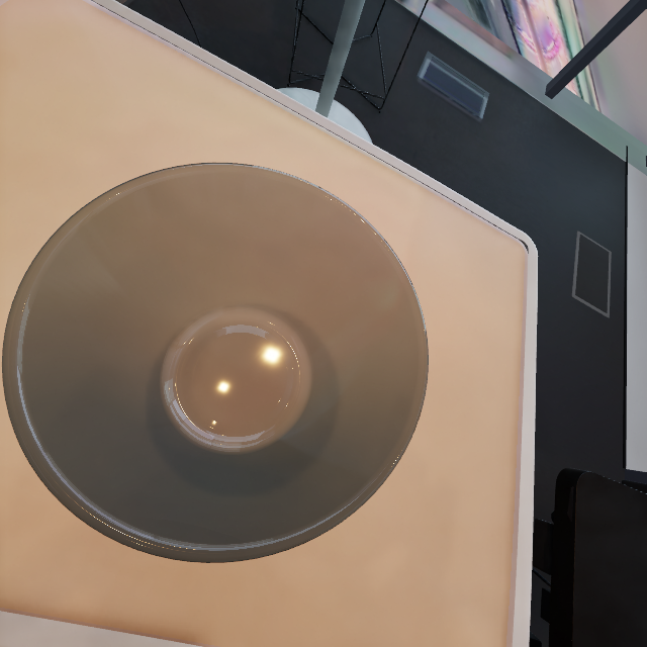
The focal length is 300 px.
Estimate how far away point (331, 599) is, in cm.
11.6
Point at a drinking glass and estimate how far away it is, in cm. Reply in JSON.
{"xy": [242, 409], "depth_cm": 11.6}
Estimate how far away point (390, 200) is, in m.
0.190
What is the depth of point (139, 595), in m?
0.101
